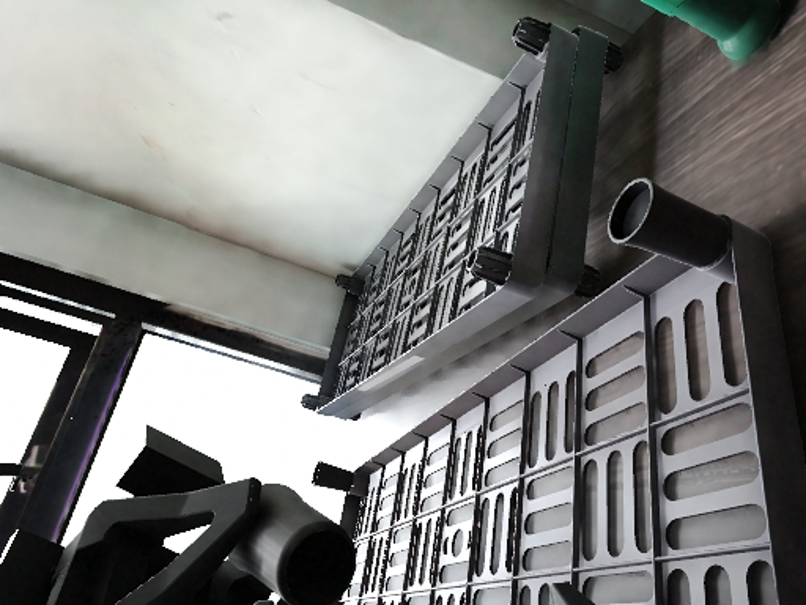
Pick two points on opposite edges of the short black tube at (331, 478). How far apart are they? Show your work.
Physical size ≈ 4.7 cm
Endpoints: (313, 472), (352, 485)
Size in pixels = √((352 - 313)² + (485 - 472)²) = 41 px
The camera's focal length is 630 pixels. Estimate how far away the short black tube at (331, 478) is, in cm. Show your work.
Distance = focal length × physical size / size in pixels = 630 × 4.7 / 41 = 72.2 cm
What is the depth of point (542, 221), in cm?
37.1
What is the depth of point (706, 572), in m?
0.23
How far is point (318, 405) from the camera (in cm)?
81.9
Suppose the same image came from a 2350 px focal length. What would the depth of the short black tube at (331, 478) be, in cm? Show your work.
Distance = focal length × physical size / size in pixels = 2350 × 4.7 / 41 = 269.4 cm
